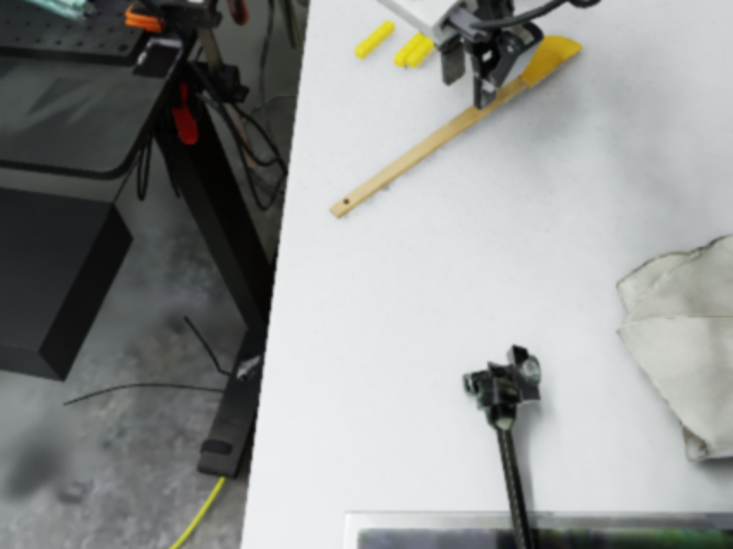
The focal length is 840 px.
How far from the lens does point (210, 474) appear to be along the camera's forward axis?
1.48m

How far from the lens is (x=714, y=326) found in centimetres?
59.1

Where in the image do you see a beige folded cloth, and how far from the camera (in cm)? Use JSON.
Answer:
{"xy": [720, 311], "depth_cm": 60.3}

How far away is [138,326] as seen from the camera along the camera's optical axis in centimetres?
173.5

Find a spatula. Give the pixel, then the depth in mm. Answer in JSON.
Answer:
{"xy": [539, 66], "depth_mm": 772}

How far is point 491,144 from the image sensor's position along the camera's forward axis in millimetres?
737

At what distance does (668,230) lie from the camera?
0.67 metres

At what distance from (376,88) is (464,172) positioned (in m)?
0.13

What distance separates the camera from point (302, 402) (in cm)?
61.8

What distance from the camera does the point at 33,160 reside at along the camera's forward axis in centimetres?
83.1

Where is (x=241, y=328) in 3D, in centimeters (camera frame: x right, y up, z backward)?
(-25.3, -10.9, -170.6)

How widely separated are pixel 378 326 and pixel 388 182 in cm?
14.0

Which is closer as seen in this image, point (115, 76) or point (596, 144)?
point (596, 144)

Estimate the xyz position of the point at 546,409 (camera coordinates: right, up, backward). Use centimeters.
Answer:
(12.7, -9.5, -59.4)

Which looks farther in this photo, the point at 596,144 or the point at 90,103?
the point at 90,103

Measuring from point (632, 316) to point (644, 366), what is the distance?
4.2 cm

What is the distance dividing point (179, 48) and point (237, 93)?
8.8cm

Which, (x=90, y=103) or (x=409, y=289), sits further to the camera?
(x=90, y=103)

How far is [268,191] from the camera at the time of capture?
190.2cm
